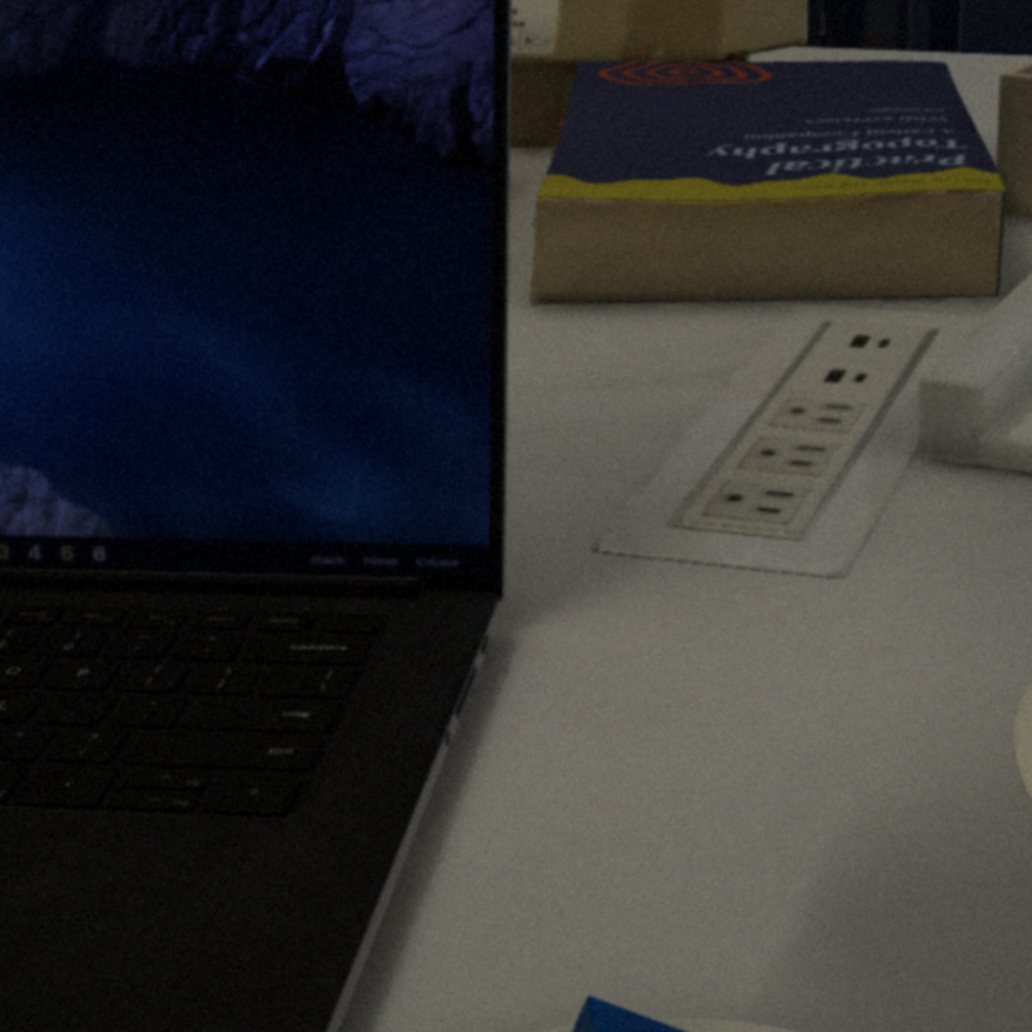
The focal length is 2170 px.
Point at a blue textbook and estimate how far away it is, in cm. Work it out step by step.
Location: (931, 208)
Edge pixels: (541, 183), (1001, 180)
Apparent size = sqrt((1001 - 541)**2 + (183 - 180)**2) = 460 px
True size ~ 18.1 cm
Depth = focal length * true size / apparent size = 2170 * 18.1 / 460 = 85.4 cm
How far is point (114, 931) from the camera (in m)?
0.457
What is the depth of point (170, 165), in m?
0.613
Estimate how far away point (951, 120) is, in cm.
94.3
